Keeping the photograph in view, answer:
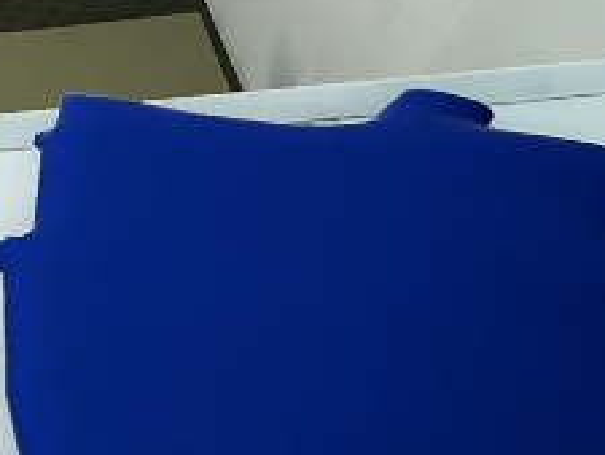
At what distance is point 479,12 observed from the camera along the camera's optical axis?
38.32 inches

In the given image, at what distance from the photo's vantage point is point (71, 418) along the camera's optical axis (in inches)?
6.42

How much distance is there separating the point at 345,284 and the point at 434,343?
0.023m

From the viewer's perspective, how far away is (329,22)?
144.4cm

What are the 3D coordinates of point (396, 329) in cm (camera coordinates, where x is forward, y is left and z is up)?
(18.9, -1.9, -2.1)

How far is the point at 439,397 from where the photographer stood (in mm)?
179

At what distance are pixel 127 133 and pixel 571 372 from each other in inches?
4.78

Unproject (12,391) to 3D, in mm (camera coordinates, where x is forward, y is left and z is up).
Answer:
(170, 61, -35)

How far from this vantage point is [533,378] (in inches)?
7.35

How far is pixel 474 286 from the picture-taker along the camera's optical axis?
203 mm

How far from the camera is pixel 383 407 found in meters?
0.174

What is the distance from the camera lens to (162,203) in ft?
0.684

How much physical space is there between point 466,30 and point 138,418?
0.910 m

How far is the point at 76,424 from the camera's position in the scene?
0.162 metres

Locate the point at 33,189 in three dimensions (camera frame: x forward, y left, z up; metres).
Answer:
(0.222, 0.074, 0.010)
